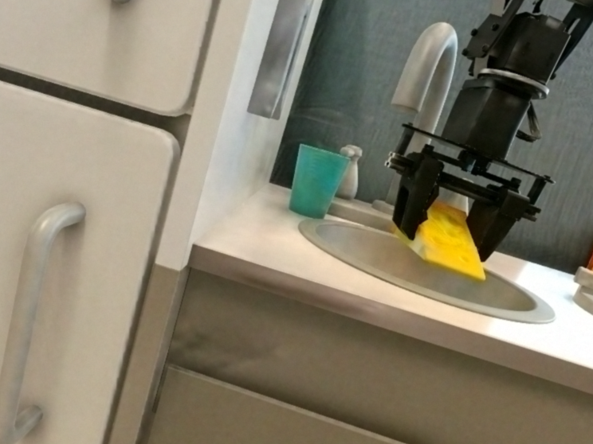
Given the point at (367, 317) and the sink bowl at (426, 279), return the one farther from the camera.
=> the sink bowl at (426, 279)
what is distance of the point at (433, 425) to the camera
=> ~224mm
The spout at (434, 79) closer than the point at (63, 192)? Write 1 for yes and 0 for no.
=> 0
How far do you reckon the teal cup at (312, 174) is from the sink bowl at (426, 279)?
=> ~123mm
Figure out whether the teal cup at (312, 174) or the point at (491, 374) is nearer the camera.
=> the point at (491, 374)
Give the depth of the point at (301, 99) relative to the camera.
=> ~485mm
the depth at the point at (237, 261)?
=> ~207mm
